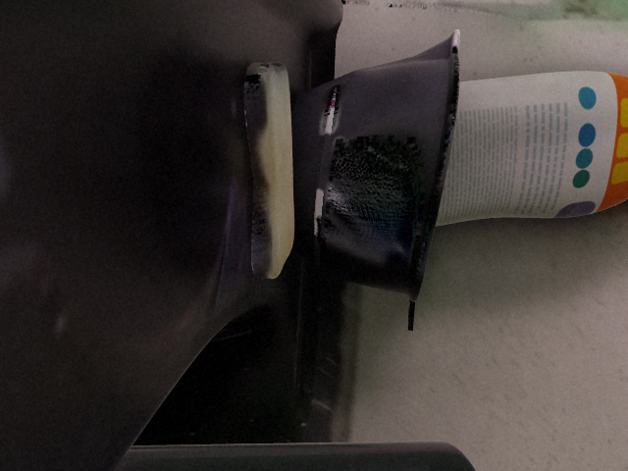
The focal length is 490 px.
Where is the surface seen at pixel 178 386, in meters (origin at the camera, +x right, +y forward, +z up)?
(-0.094, 0.339, -0.104)

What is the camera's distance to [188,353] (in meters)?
0.139

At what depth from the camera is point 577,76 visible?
0.284 m

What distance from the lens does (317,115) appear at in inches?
9.96

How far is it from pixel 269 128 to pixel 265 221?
0.122 ft

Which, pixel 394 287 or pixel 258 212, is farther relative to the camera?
pixel 394 287

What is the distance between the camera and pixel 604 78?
284mm

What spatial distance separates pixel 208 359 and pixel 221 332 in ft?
0.175

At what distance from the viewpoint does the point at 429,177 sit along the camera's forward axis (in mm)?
225

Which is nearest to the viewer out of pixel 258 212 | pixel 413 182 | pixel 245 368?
pixel 258 212

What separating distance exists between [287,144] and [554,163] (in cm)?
17.0

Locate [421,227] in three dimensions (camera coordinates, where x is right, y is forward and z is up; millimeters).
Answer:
(51, 232, 4)

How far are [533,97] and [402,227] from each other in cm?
11.9

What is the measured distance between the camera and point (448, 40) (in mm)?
257

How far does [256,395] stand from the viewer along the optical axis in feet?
1.238

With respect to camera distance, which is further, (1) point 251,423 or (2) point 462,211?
(1) point 251,423

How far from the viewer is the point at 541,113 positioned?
27.9 cm
